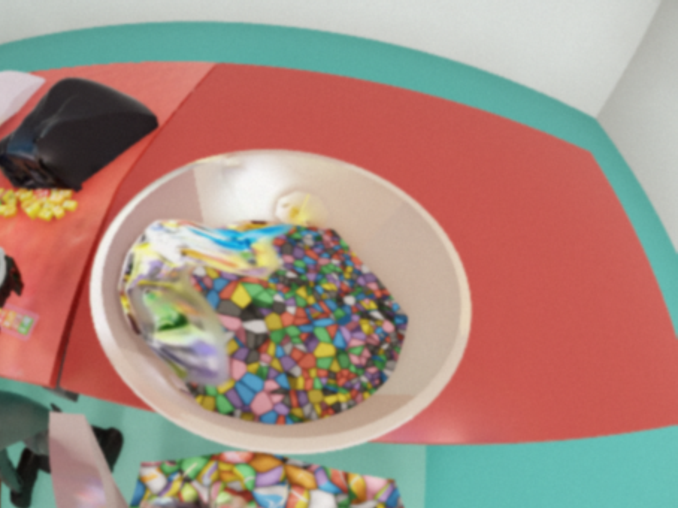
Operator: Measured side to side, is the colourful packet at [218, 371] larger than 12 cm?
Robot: no
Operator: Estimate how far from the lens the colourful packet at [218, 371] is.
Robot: roughly 33.7 cm
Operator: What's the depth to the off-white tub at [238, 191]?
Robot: roughly 49.2 cm
